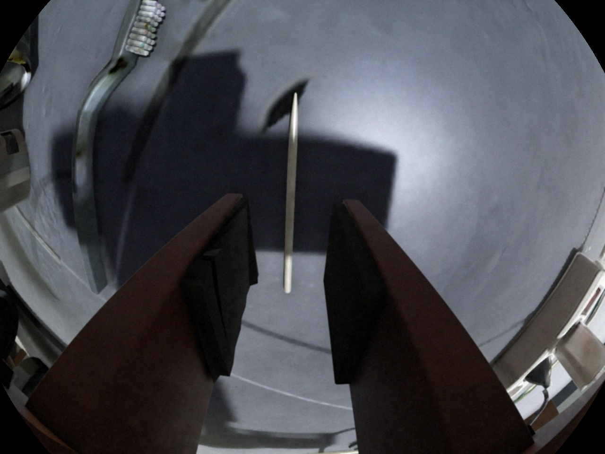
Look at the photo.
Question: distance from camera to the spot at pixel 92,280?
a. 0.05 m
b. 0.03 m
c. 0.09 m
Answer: c. 0.09 m

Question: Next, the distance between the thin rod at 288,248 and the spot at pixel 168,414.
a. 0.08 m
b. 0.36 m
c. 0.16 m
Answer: a. 0.08 m

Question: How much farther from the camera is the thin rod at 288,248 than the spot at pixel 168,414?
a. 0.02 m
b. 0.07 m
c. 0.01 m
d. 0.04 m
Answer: b. 0.07 m

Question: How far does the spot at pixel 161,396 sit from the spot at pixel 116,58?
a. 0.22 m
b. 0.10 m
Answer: b. 0.10 m

